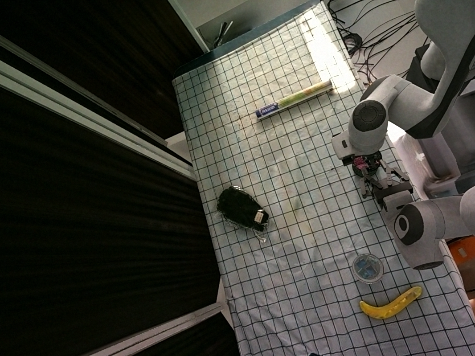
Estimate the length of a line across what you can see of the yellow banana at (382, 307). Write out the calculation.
Actual span ≈ 15.7 cm
Opposite edges: (364, 312), (416, 298)
Apparent span = sqrt((416 - 364)^2 + (312 - 298)^2) = 54 px
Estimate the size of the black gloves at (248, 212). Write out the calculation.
Actual span ≈ 23.1 cm
Opposite edges: (216, 198), (269, 222)
Apparent span = sqrt((269 - 216)^2 + (222 - 198)^2) = 58 px
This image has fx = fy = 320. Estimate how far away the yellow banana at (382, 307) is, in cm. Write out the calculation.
Depth = focal length * actual span / apparent span = 320 * 15.7 / 54 = 93.0 cm
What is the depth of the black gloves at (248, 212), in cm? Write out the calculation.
Depth = focal length * actual span / apparent span = 320 * 23.1 / 58 = 127.4 cm
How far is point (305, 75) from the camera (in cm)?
127.2
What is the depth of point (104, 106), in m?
1.693
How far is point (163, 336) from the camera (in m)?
1.282
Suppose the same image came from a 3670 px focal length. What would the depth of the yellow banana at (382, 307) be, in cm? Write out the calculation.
Depth = focal length * actual span / apparent span = 3670 * 15.7 / 54 = 1067.0 cm
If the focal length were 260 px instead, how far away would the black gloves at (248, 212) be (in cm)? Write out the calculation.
Depth = focal length * actual span / apparent span = 260 * 23.1 / 58 = 103.6 cm
